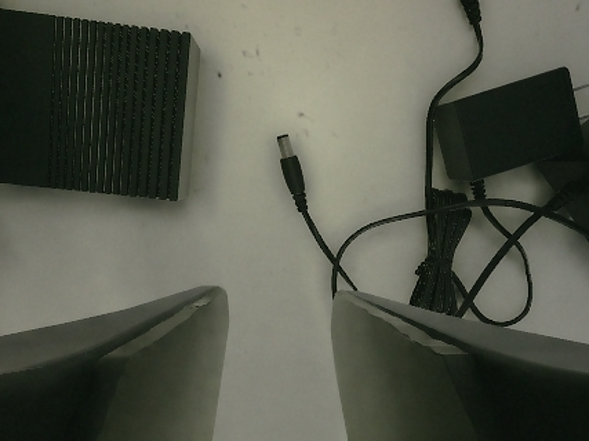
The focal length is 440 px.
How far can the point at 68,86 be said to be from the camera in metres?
0.165

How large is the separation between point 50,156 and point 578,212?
23.2 cm

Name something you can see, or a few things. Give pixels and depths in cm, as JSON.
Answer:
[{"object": "small black wall adapter", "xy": [480, 153], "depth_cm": 18.3}, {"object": "black ribbed box", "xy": [76, 70], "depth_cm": 16.4}]

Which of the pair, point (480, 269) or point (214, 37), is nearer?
point (214, 37)

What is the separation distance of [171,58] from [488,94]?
12.7 centimetres

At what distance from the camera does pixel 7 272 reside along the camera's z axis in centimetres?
19.9

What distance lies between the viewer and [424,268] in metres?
0.213

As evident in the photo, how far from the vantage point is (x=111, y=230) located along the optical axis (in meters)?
0.201

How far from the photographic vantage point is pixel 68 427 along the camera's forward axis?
0.098ft

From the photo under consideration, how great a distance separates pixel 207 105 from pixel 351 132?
67 mm

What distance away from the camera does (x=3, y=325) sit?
20.2 cm

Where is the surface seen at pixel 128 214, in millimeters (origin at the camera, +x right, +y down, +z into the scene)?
(-77, -3, 200)

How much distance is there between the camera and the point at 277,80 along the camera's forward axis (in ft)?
0.650

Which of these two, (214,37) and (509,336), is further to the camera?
(214,37)

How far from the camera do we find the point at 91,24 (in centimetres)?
16.2

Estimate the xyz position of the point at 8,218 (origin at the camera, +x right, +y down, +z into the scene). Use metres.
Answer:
(-0.131, -0.001, 0.196)

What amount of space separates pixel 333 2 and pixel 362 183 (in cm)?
8.2
